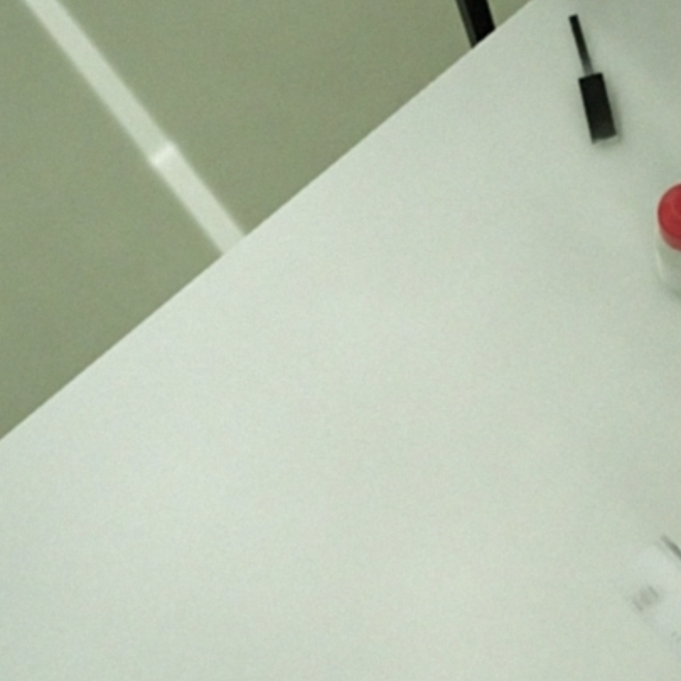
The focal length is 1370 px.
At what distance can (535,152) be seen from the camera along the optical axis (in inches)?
50.78

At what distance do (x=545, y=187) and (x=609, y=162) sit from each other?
0.06 meters

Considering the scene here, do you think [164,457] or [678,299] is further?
[164,457]

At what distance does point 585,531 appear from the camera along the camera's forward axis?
118.9 centimetres

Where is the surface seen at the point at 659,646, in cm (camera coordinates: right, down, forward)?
(27.3, 26.2, 114.8)

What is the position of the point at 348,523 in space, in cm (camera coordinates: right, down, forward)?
(0.7, 16.8, 125.0)

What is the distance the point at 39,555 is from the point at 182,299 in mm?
283

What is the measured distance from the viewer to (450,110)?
4.345 feet

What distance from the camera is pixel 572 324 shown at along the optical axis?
1.24 m

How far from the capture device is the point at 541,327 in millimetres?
1246

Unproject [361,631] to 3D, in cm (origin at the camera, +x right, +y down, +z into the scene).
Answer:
(1.9, 26.2, 122.2)

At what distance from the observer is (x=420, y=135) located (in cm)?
132.6

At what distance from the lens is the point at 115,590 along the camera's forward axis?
129.6 cm

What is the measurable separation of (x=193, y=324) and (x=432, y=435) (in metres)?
0.27

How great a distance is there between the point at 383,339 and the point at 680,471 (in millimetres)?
301

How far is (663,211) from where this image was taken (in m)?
1.08

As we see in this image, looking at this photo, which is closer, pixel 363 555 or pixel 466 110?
pixel 363 555

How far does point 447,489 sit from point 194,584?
25.4 centimetres

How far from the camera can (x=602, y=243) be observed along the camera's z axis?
1.25 metres

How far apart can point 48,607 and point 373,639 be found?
1.056ft
